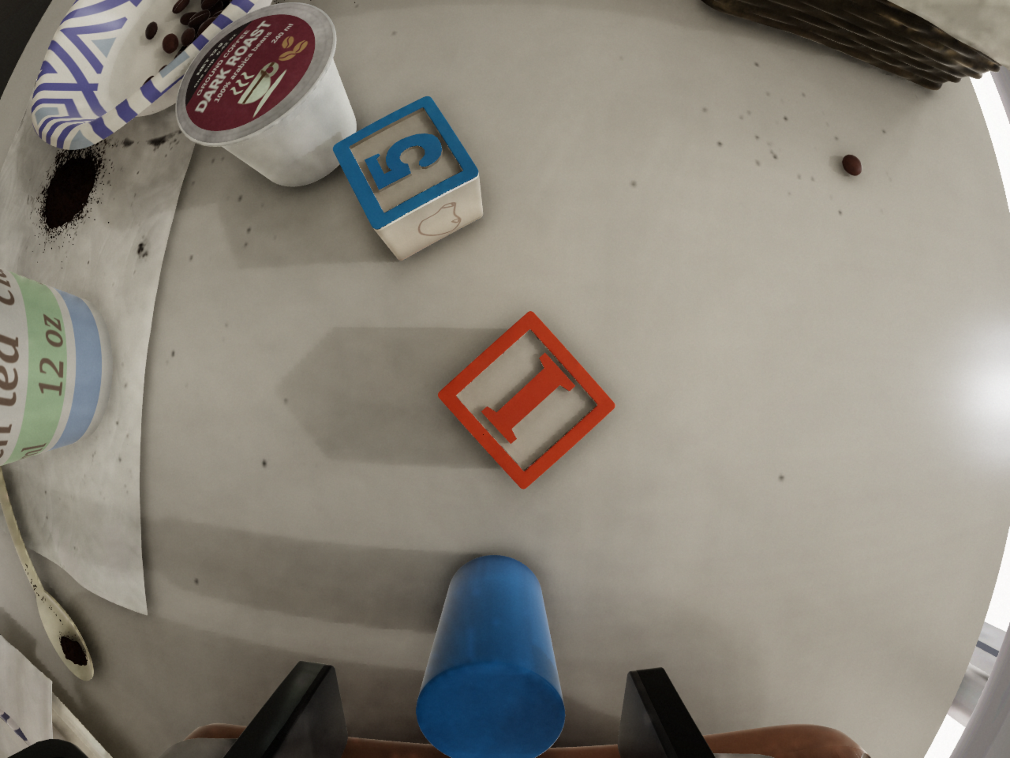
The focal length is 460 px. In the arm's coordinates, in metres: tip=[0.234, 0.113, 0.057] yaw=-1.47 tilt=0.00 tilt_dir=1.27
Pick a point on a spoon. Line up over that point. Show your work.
Spoon: pixel (61, 639)
Spot straight below the gripper: (489, 594)
Offset right in the image ~ -0.215 m
Offset up in the image ~ -0.062 m
Image right, in the arm's axes = (cos(yaw), sin(yaw)) = (cos(-1.47), sin(-1.47)) = (0.101, -0.995)
Image up, in the arm's axes = (-sin(yaw), cos(yaw)) = (0.995, 0.101)
Move = offset right * image right + offset up * image up = -0.215 * (0.101, -0.995) + (-0.062) * (0.995, 0.101) = (-0.083, 0.208) m
Target = tip + move = (0.234, 0.113) + (-0.083, 0.208) = (0.151, 0.321) m
Distance to move = sqrt((-0.083)**2 + 0.208**2) = 0.224 m
Lined up before moving (within 0.02 m)? 0.224 >= 0.02, so no
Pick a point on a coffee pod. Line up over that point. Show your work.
Coffee pod: pixel (253, 80)
Spot straight below the gripper: (489, 594)
Offset right in the image ~ -0.059 m
Offset up in the image ~ 0.143 m
Image right, in the arm's axes = (cos(yaw), sin(yaw)) = (cos(-1.47), sin(-1.47)) = (0.101, -0.995)
Image up, in the arm's axes = (-sin(yaw), cos(yaw)) = (0.995, 0.101)
Move = offset right * image right + offset up * image up = -0.059 * (0.101, -0.995) + 0.143 * (0.995, 0.101) = (0.136, 0.073) m
Target = tip + move = (0.234, 0.113) + (0.136, 0.073) = (0.370, 0.186) m
Distance to move = sqrt(0.136**2 + 0.073**2) = 0.154 m
Lined up before moving (within 0.02 m)? 0.154 >= 0.02, so no
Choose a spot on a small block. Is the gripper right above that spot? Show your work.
Small block: pixel (409, 158)
Spot straight below the gripper: (489, 594)
Offset right in the image ~ -0.019 m
Offset up in the image ~ 0.122 m
Image right, in the arm's axes = (cos(yaw), sin(yaw)) = (cos(-1.47), sin(-1.47)) = (0.101, -0.995)
Image up, in the arm's axes = (-sin(yaw), cos(yaw)) = (0.995, 0.101)
Move = offset right * image right + offset up * image up = -0.019 * (0.101, -0.995) + 0.122 * (0.995, 0.101) = (0.119, 0.031) m
Target = tip + move = (0.234, 0.113) + (0.119, 0.031) = (0.353, 0.144) m
Distance to move = sqrt(0.119**2 + 0.031**2) = 0.123 m
Lined up (within 0.02 m)? 0.123 >= 0.02, so no
